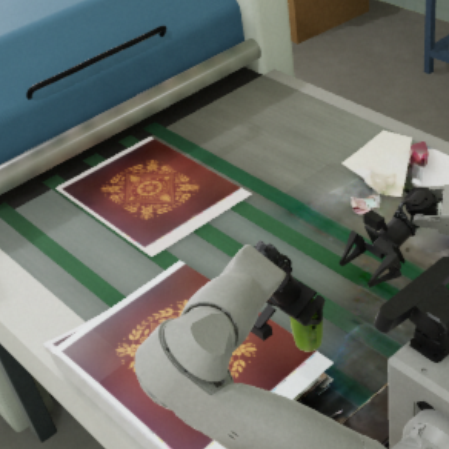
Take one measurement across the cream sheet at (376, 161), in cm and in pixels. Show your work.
Actual size ≈ 19.1 cm
Edge pixels: (350, 156), (407, 167)
Size in the image = √((407 - 350)² + (167 - 156)²) = 58 px
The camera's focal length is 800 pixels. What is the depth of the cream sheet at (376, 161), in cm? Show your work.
Distance from the camera = focal length × actual size / size in the image = 800 × 19.1 / 58 = 263.4 cm
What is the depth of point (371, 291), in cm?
209.5
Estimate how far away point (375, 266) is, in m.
2.17
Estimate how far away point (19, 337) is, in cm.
207.8
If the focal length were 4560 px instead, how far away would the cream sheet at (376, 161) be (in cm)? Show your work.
Distance from the camera = focal length × actual size / size in the image = 4560 × 19.1 / 58 = 1501.7 cm
